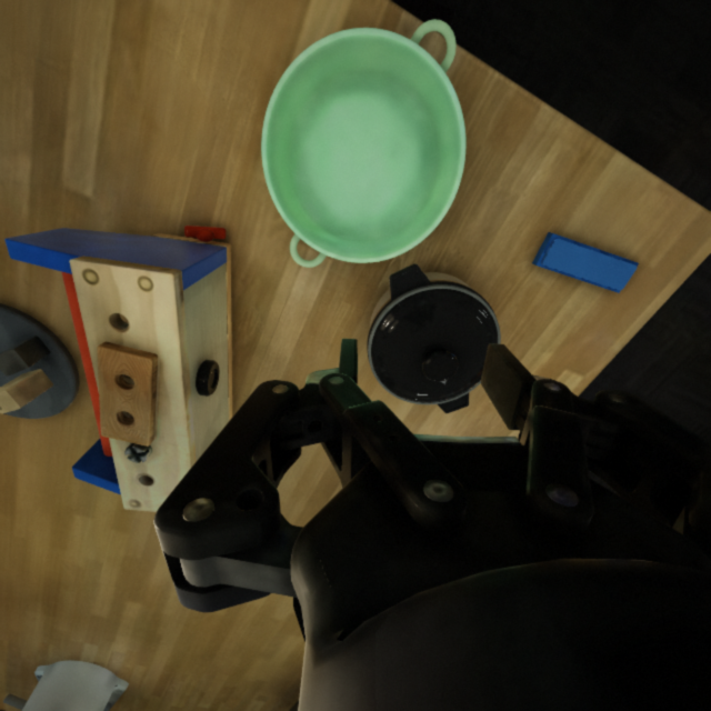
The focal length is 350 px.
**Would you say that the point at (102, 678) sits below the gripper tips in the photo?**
Yes.

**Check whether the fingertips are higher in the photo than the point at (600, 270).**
No.

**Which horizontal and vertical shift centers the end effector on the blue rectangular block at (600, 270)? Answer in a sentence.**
Move 0.207 metres right and 0.001 metres up.

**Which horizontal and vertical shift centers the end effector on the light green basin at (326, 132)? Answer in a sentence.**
Move 0.058 metres left and 0.117 metres up.

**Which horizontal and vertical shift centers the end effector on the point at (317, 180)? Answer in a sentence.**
Move 0.067 metres left and 0.080 metres up.

